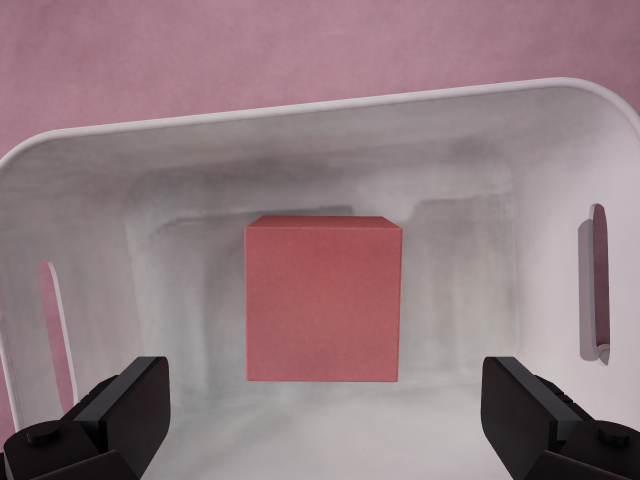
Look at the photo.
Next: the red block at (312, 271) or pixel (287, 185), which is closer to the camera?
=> red block at (312, 271)
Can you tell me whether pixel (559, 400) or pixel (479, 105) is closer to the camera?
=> pixel (559, 400)
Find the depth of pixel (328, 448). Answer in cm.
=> 24.0
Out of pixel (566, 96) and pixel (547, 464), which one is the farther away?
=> pixel (566, 96)
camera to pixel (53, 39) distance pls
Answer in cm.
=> 26.9
